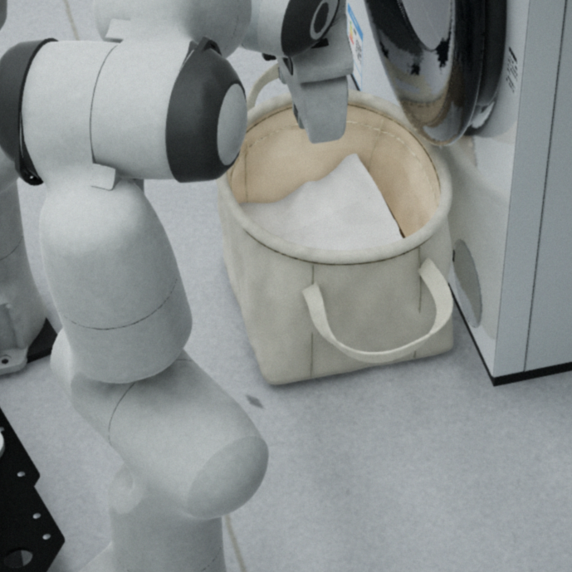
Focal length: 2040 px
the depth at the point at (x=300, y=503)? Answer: 2.24 metres from the camera.
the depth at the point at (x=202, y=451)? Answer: 1.79 metres from the camera.
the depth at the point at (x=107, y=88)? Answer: 1.64 metres from the camera.
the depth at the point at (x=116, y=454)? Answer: 2.29 metres from the camera.
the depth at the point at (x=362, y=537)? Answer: 2.21 metres from the camera.
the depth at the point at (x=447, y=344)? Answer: 2.38 metres from the camera.
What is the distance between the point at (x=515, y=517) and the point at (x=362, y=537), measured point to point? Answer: Looks like 0.17 metres.
